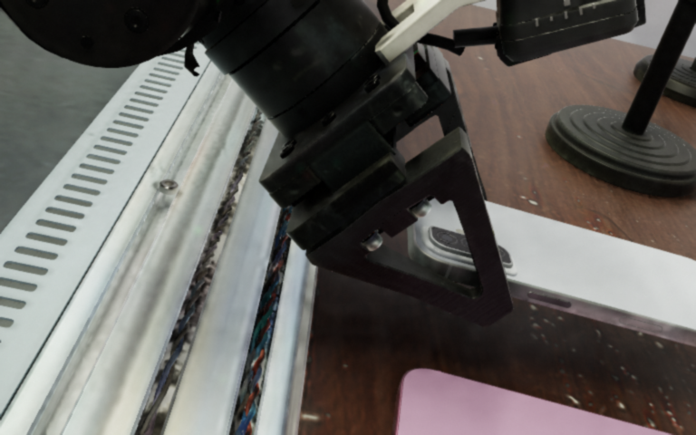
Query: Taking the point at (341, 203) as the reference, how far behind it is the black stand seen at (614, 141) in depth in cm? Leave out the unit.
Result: 27.8
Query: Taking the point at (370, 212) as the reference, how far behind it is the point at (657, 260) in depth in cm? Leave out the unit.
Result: 9.2
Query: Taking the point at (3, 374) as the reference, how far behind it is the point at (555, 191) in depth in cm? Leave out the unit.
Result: 23.6
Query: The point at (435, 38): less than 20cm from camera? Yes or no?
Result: No
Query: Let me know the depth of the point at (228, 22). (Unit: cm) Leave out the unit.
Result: 27.0
